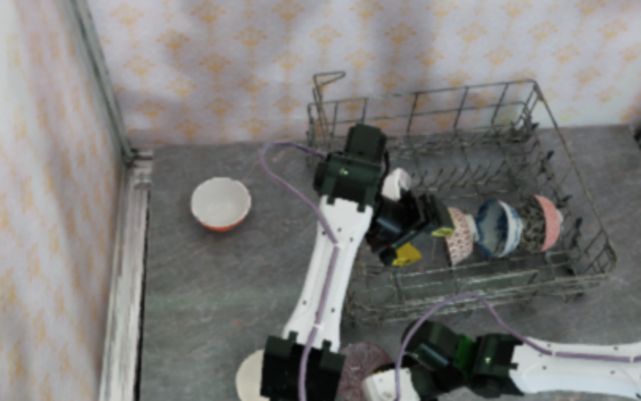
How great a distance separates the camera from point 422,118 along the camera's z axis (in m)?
1.474

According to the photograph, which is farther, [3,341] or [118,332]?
[118,332]

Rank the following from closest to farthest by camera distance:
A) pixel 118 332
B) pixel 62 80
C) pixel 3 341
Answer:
pixel 3 341 < pixel 62 80 < pixel 118 332

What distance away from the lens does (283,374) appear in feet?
2.437

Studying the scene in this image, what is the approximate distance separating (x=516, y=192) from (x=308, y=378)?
2.672 ft

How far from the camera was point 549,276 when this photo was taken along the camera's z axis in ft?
4.131

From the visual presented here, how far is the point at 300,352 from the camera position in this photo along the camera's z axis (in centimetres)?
74.8

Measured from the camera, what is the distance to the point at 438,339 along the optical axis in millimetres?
926

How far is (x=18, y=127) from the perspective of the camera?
87.0 centimetres

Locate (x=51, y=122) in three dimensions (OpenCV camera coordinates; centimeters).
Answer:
(-41.0, -11.8, 100.8)

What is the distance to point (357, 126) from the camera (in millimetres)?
882

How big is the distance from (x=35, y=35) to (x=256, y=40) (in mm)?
417

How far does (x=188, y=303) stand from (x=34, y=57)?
0.520 metres

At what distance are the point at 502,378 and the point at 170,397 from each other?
0.576 meters

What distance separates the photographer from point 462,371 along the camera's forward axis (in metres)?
0.938

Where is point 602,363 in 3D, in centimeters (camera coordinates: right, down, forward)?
(35.0, 20.3, 81.4)

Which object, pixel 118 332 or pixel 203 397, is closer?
pixel 203 397
